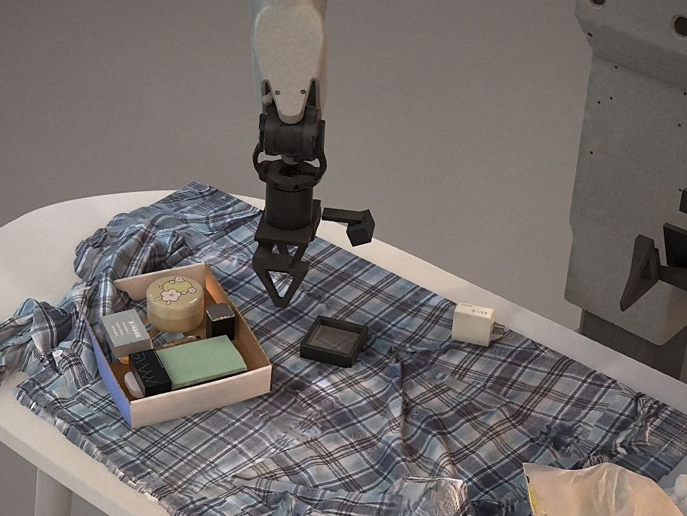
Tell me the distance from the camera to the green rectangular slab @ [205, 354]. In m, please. Depth: 1.95 meters.
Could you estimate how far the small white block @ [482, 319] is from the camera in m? 2.01 meters, roughly.
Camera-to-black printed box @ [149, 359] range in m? 1.92 meters from the camera.
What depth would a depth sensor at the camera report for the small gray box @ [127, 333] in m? Roughly 1.95 meters from the viewpoint.
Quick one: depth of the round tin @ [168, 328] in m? 2.01 meters from the camera.
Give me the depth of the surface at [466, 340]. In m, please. Maybe 2.03 meters.
